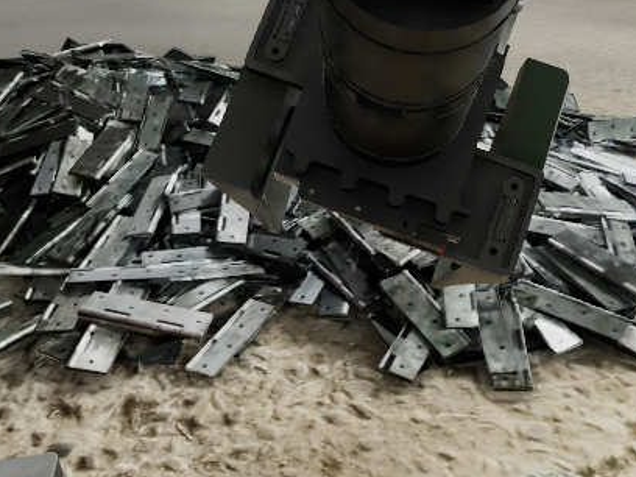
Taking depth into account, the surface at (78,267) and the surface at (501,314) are 46.1 cm apart.
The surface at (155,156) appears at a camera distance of 95.4 cm.
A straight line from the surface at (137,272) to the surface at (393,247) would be 27.9 cm long.
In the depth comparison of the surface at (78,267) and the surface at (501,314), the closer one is the surface at (501,314).
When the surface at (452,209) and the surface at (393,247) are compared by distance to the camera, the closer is the surface at (452,209).
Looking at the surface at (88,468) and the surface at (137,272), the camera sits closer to the surface at (88,468).
